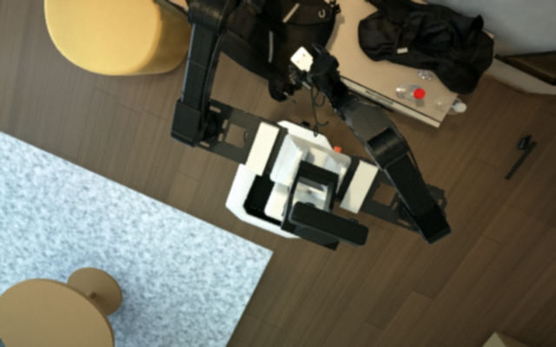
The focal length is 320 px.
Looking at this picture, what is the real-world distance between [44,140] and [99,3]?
1181mm

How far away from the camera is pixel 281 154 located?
89.5cm

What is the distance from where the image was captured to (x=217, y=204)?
7.064 ft

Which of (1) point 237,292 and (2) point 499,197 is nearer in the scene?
(2) point 499,197

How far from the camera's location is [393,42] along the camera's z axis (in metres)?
1.092

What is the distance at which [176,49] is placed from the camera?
1694 millimetres

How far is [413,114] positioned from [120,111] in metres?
1.733

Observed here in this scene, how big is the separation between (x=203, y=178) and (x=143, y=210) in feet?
1.655

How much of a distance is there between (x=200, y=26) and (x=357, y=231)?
474 mm

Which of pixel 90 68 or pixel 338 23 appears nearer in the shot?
pixel 338 23

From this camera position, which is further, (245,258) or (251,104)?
(245,258)

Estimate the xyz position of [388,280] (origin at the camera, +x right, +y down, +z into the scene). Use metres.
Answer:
(0.766, 0.742, 2.200)

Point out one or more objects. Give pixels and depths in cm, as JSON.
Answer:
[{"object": "clear plastic bottle", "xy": [406, 94], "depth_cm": 108.2}, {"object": "black bag", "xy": [473, 50], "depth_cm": 105.1}]

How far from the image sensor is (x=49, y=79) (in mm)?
2009

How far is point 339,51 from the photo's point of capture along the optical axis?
120.9 cm

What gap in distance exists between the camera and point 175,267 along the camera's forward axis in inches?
91.44

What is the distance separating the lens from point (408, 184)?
68.0 cm

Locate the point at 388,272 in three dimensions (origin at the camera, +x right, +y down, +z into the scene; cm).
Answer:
(76.0, 68.3, 218.3)
